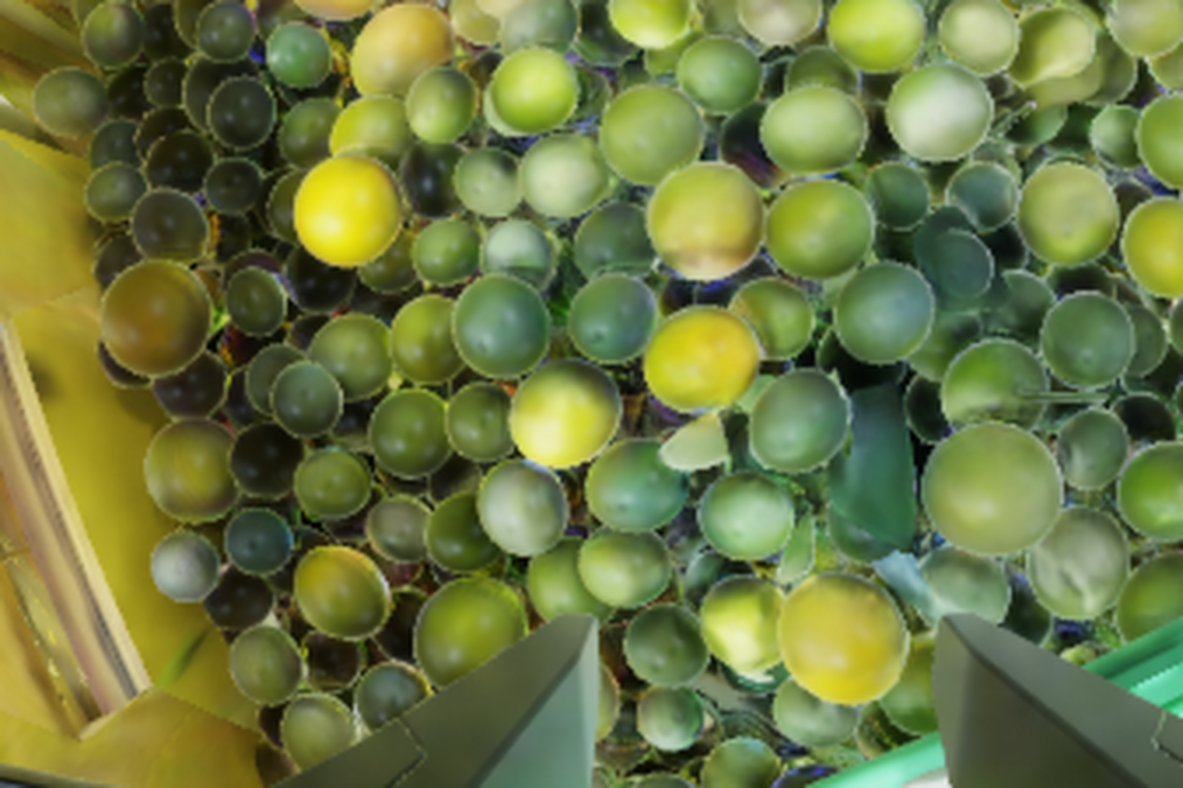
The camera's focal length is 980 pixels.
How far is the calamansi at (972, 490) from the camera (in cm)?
19.3
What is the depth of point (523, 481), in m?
0.20
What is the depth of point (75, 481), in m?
0.19
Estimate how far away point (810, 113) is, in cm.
19.4
